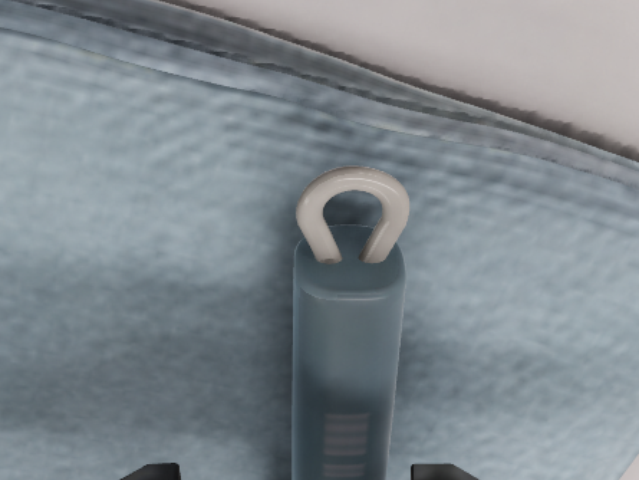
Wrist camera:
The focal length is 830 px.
**Question:** Where along the depth axis is the blue handled utensil at (328, 305), counting from the camera?
A: 16 centimetres
B: 9 centimetres
**Answer:** B: 9 centimetres

**Question:** Say how far the blue handled utensil at (328, 305) is from the surface at (86, 97). Round it.
**Answer:** 4 centimetres.

**Question:** Need depth of the surface at (556, 122) from the camera.
A: 32 centimetres
B: 11 centimetres
C: 19 centimetres
D: 7 centimetres
**Answer:** B: 11 centimetres

**Question:** Camera-to-surface at (407, 390) range?
A: 30 centimetres
B: 19 centimetres
C: 13 centimetres
**Answer:** C: 13 centimetres

**Question:** What's the distance to the surface at (86, 97) from the camera position?
A: 19 centimetres
B: 37 centimetres
C: 10 centimetres
**Answer:** C: 10 centimetres

